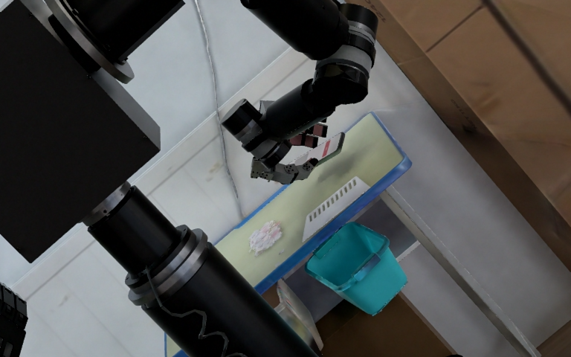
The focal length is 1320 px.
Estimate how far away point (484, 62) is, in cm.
282.7
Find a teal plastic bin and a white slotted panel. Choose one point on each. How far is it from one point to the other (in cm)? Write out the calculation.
Teal plastic bin: at (362, 279), depth ~ 258.8 cm
White slotted panel: at (308, 229), depth ~ 273.7 cm
Gap in the image plane ~ 13.9 cm
Depth gap = 273.7 - 258.8 = 14.9 cm
Distance = sqrt(gap in the image plane**2 + depth gap**2) = sqrt(13.9**2 + 14.9**2) = 20.4 cm
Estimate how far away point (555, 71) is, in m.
2.83
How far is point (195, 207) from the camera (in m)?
3.11
